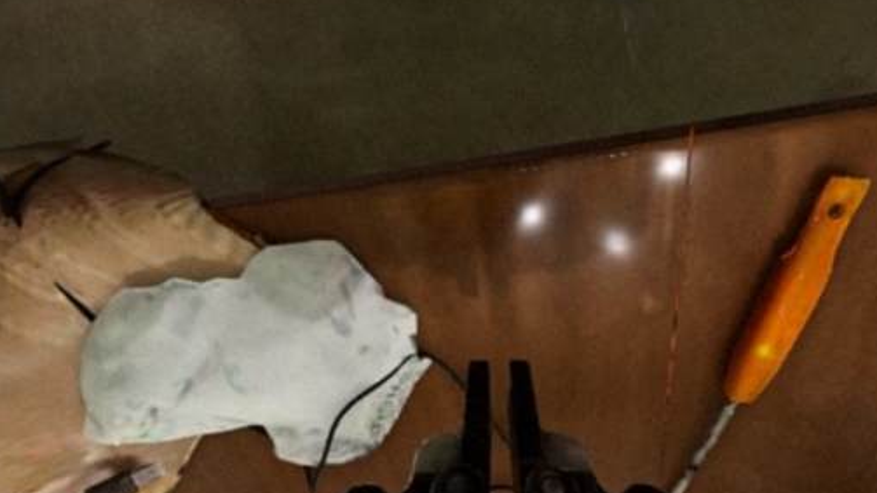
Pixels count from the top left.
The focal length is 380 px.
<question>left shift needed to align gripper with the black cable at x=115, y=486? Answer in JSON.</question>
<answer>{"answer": true}</answer>
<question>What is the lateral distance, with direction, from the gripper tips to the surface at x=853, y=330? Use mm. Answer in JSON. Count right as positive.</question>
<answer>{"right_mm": 161}</answer>
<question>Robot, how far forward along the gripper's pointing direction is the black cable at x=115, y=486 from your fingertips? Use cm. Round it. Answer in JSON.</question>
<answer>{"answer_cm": 3}</answer>
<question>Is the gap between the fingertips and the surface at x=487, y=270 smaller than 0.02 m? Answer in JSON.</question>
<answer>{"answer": false}</answer>
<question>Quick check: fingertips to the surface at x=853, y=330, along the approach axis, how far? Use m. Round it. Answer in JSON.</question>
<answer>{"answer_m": 0.04}</answer>
